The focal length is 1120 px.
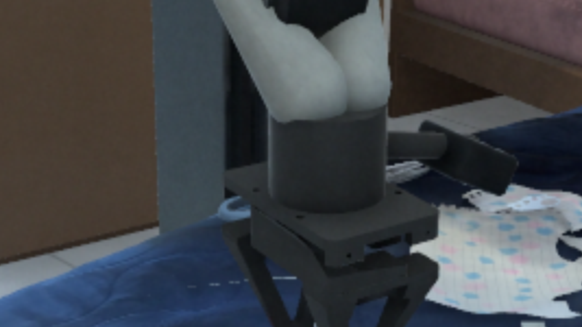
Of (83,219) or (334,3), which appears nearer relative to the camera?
(334,3)

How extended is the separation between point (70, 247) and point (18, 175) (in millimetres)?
254

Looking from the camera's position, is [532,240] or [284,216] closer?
[284,216]

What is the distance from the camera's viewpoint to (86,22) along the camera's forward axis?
7.393ft

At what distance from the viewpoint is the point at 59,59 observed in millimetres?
2248

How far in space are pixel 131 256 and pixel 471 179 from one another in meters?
0.366

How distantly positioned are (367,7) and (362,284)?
0.432 ft

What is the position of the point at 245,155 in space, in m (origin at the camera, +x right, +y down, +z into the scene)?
(-0.047, -0.008, 1.178)

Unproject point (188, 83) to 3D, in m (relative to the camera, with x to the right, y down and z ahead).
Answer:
(-0.106, -0.082, 1.175)

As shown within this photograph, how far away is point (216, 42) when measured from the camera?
1.135 metres

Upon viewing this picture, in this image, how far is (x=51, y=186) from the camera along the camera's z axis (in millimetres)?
2324

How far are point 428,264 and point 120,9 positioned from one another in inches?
71.99

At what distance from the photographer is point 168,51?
3.867 feet

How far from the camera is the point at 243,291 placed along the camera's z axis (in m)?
0.804

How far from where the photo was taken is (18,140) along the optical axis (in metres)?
2.253

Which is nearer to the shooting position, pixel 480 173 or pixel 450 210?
pixel 480 173

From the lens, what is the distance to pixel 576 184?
998mm
